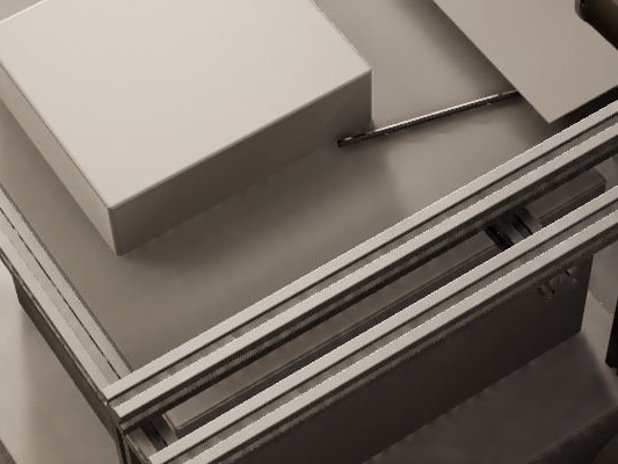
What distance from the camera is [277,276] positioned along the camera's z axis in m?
1.581

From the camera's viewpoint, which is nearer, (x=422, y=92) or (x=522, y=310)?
(x=422, y=92)

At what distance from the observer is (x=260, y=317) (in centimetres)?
153.6

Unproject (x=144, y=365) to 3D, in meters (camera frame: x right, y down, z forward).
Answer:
(-0.132, 0.108, 1.535)

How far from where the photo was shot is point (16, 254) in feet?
5.275

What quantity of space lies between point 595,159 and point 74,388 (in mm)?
711

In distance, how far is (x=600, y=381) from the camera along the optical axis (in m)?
2.073

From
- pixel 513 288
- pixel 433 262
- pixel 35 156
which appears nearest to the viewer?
pixel 513 288

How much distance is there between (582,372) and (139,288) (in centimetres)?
67.5

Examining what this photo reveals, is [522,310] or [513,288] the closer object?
[513,288]

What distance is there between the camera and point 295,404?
4.867 feet

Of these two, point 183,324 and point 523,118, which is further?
point 523,118

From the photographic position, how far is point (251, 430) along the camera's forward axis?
147.1 centimetres

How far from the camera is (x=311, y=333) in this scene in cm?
178.7

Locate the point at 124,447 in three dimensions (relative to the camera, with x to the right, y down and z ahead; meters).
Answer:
(-0.150, 0.175, 1.555)

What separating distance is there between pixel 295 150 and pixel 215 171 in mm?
84

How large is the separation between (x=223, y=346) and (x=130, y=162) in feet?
0.567

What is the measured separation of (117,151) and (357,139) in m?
0.216

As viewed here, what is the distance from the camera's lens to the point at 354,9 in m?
1.748

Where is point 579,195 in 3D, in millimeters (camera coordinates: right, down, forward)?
(266, -36, 1871)

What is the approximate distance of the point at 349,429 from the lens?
1.942 meters

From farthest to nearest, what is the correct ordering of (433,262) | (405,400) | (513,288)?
(405,400) → (433,262) → (513,288)

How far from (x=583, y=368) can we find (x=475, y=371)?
0.138 meters
